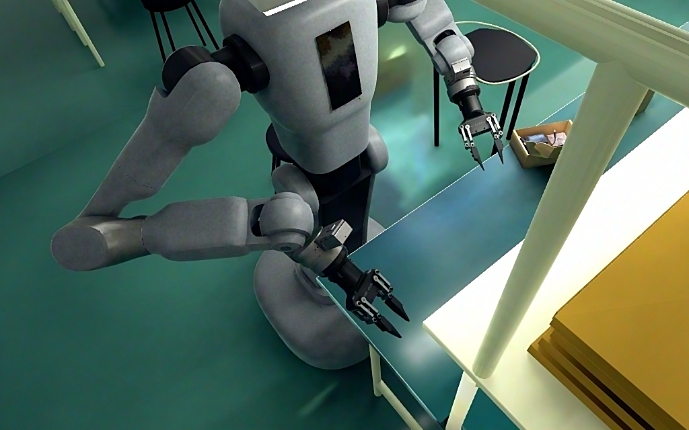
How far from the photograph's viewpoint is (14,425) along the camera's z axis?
1.716 metres

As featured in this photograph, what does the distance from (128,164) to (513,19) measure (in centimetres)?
68.1

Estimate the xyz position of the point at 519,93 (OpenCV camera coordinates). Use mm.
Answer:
(799, -557, 2128)

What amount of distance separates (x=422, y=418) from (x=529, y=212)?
0.851m

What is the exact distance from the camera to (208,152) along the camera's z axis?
248.3cm

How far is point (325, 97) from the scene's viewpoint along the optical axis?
2.772 ft

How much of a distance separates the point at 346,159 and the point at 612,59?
0.808 metres

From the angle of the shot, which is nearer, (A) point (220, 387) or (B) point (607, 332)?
(B) point (607, 332)

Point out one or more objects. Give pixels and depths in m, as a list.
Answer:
- brown cardboard box (537, 158): 1.258 m

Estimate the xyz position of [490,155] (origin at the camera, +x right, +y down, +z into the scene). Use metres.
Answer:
(0.721, -0.295, 2.311)

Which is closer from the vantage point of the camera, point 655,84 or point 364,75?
point 655,84

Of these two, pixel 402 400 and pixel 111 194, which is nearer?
pixel 111 194

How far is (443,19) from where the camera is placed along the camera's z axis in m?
1.130

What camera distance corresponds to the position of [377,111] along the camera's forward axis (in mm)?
2567

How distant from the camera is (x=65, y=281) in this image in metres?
2.073

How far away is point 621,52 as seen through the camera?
223 mm

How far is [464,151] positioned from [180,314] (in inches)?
60.22

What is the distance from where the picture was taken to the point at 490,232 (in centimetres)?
117.4
